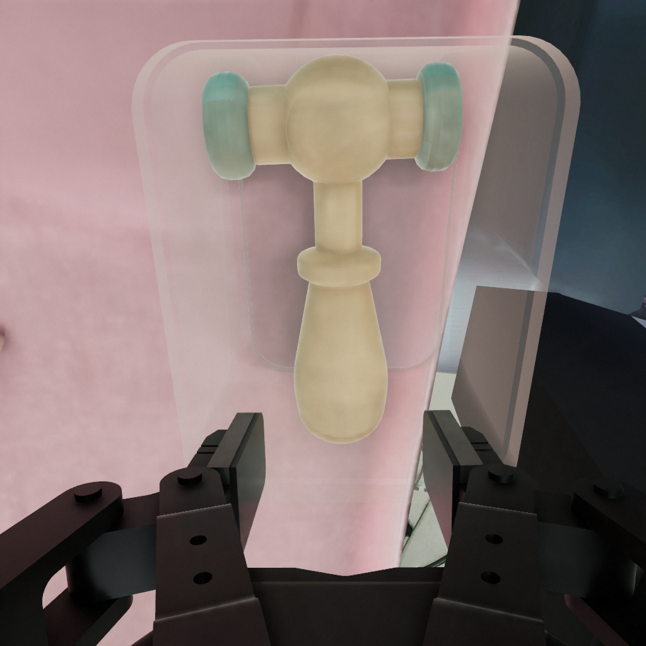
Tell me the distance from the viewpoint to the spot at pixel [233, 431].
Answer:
13.6cm
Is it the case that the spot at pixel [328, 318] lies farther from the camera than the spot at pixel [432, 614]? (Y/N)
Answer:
Y
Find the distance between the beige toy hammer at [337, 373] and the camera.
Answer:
17.5cm
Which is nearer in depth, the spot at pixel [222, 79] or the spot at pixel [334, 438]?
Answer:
the spot at pixel [222, 79]
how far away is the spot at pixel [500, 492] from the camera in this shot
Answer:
10.1cm
